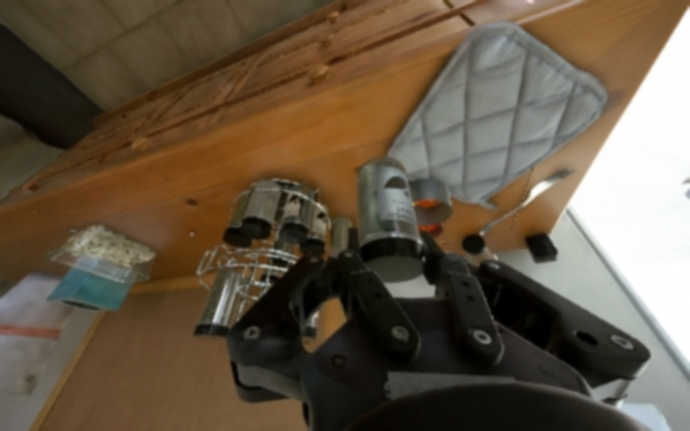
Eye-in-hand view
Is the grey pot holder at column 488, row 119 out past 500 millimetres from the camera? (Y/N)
N.
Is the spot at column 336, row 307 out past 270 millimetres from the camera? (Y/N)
Y.
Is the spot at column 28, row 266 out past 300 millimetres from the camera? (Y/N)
Y.
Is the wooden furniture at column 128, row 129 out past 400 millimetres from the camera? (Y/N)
Y.
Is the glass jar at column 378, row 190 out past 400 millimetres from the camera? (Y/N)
N.
